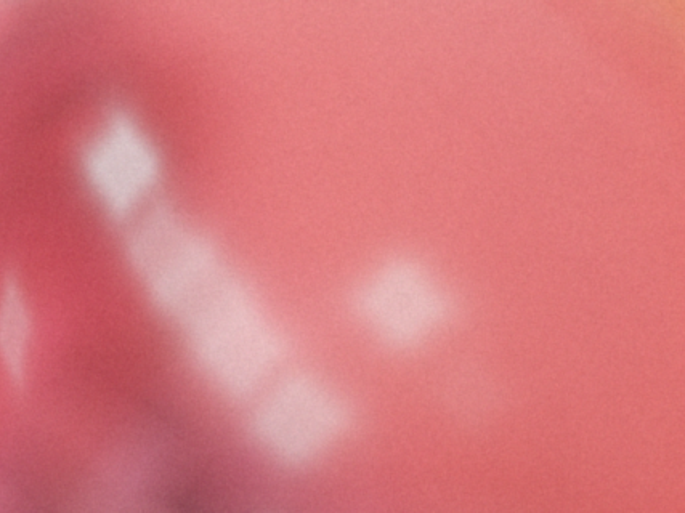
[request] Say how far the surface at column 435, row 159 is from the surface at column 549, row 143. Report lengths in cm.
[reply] 0.4 cm.
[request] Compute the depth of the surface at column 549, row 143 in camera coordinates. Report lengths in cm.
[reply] 3.2 cm.
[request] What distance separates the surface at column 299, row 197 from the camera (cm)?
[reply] 2.9 cm.
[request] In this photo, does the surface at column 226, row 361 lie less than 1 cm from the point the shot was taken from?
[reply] No.
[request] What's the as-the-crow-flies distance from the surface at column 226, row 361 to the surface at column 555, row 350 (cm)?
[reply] 1.0 cm.
